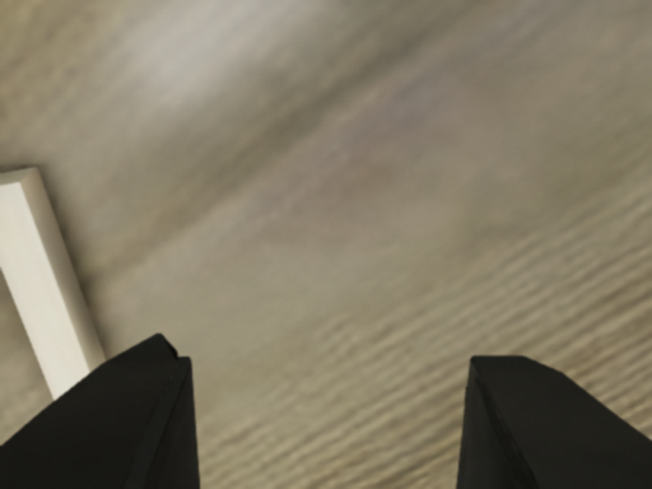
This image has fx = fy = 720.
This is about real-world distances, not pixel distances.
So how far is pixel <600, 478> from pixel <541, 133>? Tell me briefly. Between pixel <600, 478> and pixel <541, 133>, the distance is 3.8 inches.
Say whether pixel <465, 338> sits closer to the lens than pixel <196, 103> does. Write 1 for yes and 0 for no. 0
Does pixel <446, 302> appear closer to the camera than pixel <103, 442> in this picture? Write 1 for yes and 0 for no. 0
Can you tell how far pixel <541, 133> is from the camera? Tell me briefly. The scene depth at pixel <541, 133> is 5.8 inches.
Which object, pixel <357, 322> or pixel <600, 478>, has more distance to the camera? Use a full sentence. Of pixel <357, 322> and pixel <600, 478>, the more remote from the camera is pixel <357, 322>.
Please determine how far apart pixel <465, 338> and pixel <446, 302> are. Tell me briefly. The Euclidean distance from pixel <465, 338> to pixel <446, 302> measures 0.4 inches.
